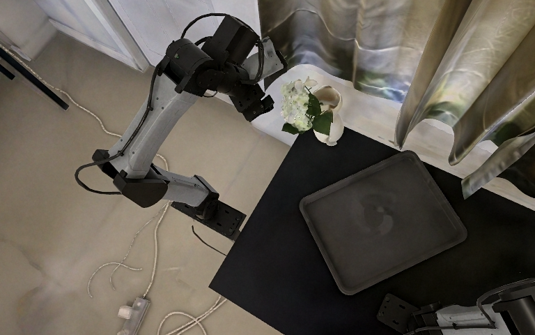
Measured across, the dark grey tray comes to 36 cm.
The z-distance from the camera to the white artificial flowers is 86 cm.
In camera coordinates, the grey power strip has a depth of 169 cm.
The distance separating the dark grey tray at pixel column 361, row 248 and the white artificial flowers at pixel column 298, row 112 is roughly 41 cm.
